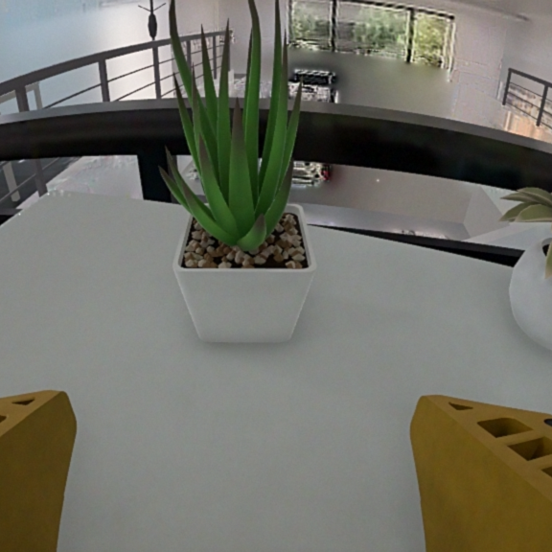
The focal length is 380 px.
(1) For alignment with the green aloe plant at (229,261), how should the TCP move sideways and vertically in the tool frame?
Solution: 0.6 cm left, 1.6 cm up.
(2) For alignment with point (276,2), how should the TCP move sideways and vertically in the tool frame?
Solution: 1.0 cm right, 10.8 cm up.
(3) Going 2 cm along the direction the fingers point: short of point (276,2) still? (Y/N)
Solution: Y.
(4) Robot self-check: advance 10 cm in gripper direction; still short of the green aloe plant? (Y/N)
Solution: N.
